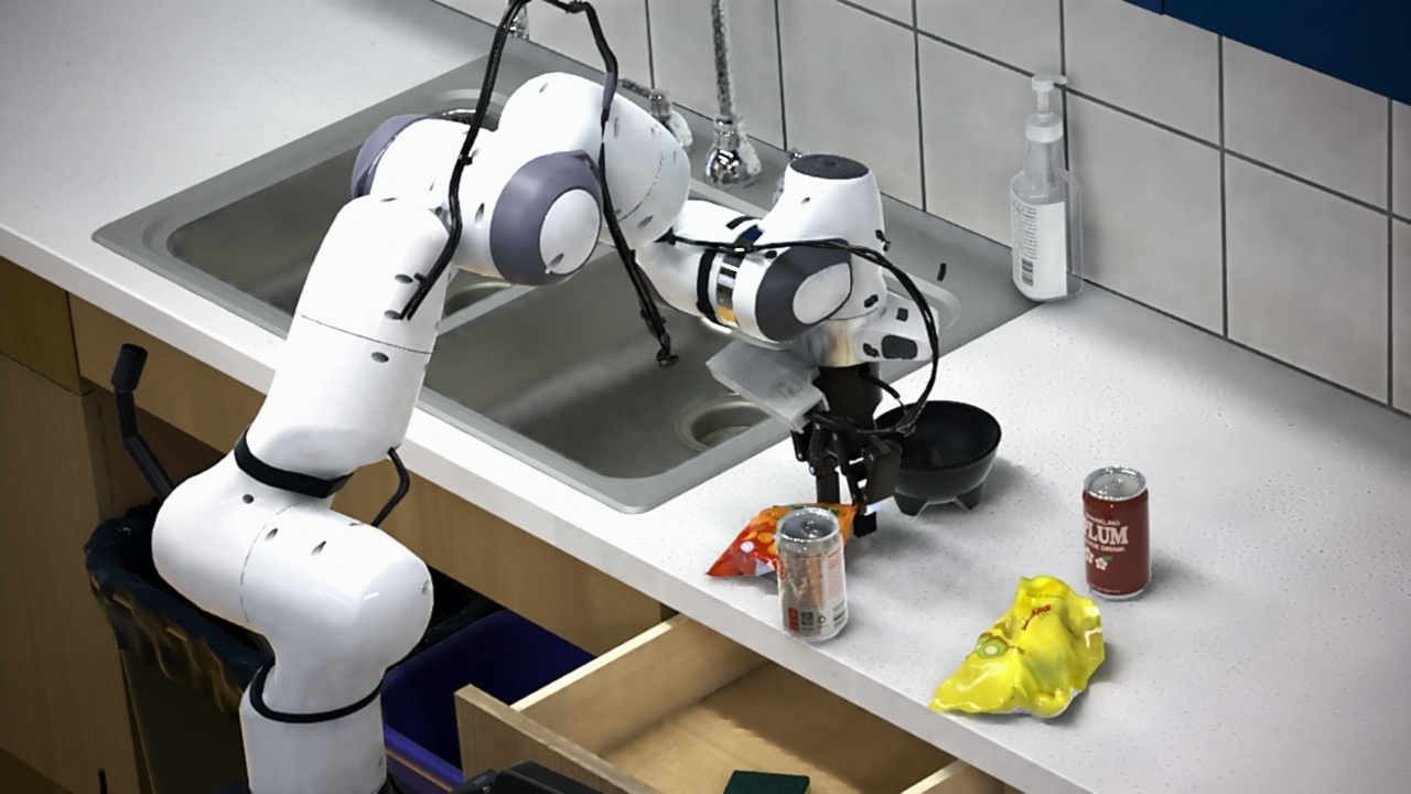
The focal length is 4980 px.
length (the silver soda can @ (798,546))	0.1 m
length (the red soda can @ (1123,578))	0.1 m
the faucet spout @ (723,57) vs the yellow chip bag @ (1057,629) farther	The faucet spout
